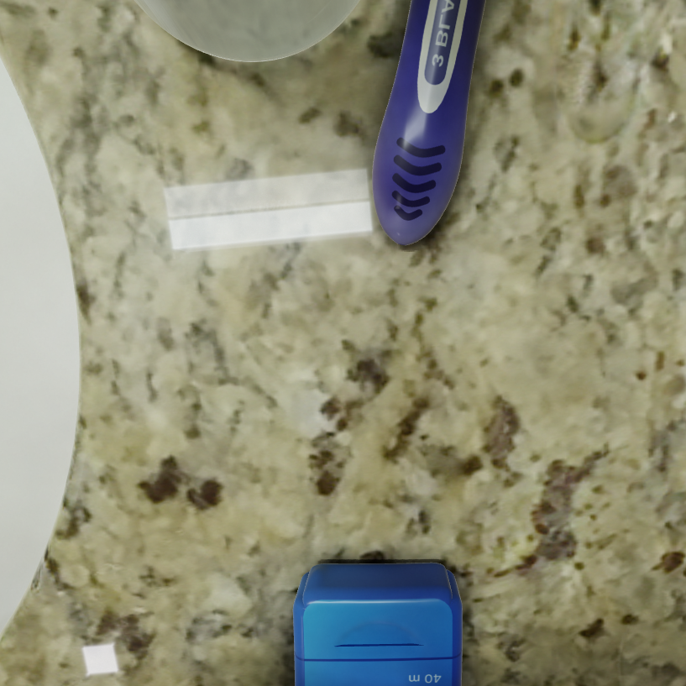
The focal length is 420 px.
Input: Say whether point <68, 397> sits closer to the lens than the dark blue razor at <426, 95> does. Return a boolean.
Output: false
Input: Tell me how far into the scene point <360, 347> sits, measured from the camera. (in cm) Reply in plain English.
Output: From the lens, point <360, 347> is about 10.4 cm away.
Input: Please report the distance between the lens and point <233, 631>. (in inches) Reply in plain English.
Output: Point <233, 631> lies at roughly 4.5 in from the camera.
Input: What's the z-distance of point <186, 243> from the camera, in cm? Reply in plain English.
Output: In this image, the depth of point <186, 243> is roughly 10.5 cm.
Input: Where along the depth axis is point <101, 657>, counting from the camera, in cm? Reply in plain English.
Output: The distance from the camera to point <101, 657> is 11.7 cm.
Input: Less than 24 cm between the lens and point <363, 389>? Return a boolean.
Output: true
